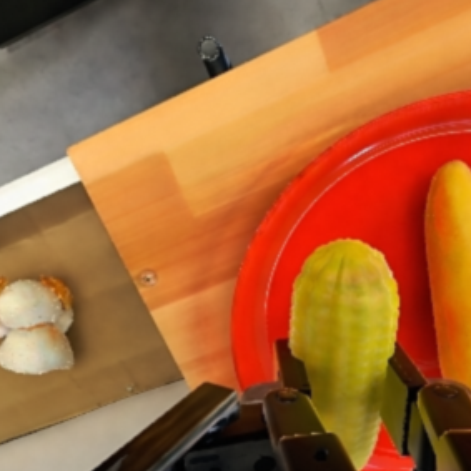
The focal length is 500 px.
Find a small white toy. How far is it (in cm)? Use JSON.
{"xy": [42, 338], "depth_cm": 30.0}
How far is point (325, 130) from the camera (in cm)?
19.3
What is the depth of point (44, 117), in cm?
73.5
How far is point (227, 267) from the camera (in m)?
0.21
